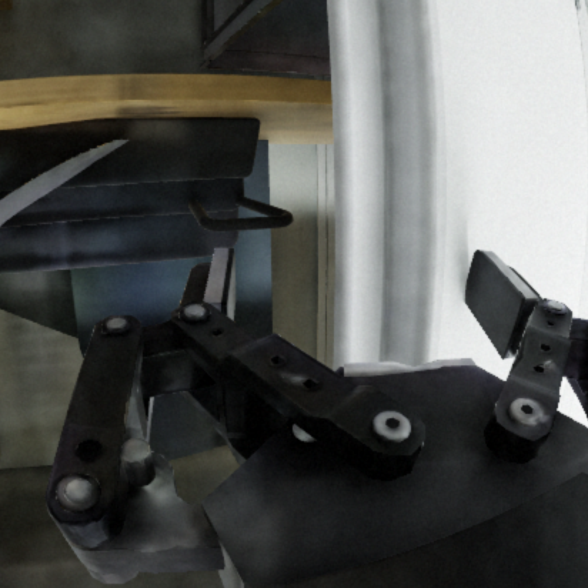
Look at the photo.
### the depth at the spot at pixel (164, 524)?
67 mm.

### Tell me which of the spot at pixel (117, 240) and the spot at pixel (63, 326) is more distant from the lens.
The spot at pixel (63, 326).

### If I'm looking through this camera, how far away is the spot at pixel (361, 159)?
129 mm.

